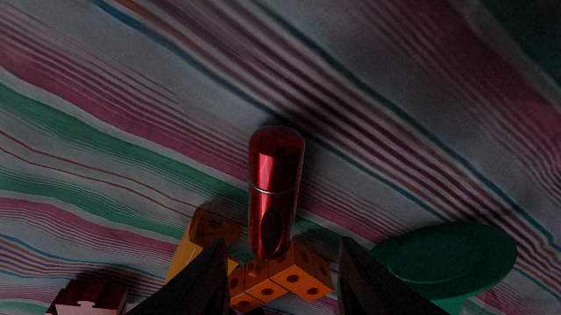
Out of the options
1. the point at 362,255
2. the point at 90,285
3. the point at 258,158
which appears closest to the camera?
the point at 362,255

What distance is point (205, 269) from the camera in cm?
7.2

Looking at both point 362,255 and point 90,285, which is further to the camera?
point 90,285

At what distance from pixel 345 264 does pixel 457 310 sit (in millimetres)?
124

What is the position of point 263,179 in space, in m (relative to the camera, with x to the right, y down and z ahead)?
(-0.007, 0.009, 0.107)

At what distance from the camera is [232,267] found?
138 mm

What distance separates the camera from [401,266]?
14.9 centimetres

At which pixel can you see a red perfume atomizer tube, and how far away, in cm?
(270,169), 10.3 cm

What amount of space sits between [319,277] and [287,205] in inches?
2.75

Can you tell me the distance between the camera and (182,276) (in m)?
0.07

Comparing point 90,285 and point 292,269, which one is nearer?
point 292,269

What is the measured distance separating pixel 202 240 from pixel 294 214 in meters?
0.07

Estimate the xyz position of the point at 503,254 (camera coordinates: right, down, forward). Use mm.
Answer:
(118, 51, 137)

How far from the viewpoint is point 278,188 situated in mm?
108

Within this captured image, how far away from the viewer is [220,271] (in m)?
0.08

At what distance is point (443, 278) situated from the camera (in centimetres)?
13.7

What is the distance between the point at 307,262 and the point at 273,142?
0.09m

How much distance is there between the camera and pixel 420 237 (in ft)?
0.51
